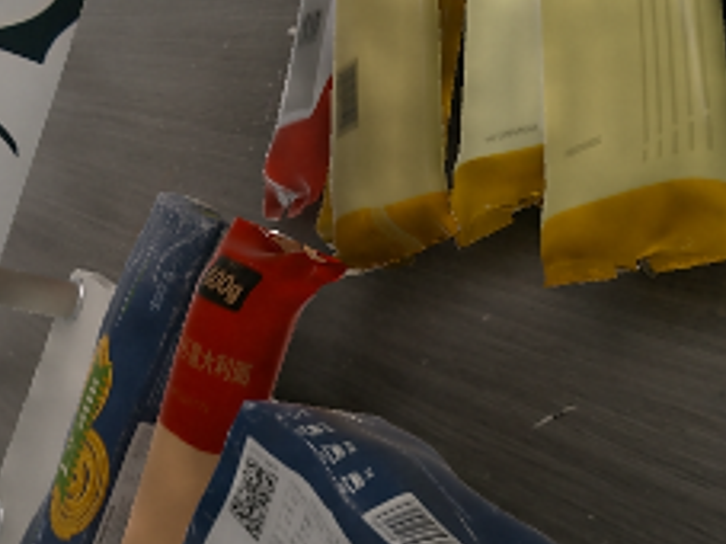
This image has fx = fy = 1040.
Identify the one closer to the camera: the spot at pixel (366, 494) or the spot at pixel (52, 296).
The spot at pixel (366, 494).
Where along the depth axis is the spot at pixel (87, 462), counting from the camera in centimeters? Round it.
53 cm, roughly.
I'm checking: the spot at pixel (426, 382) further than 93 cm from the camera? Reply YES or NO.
NO
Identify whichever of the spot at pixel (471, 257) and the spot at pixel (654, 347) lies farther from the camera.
The spot at pixel (471, 257).
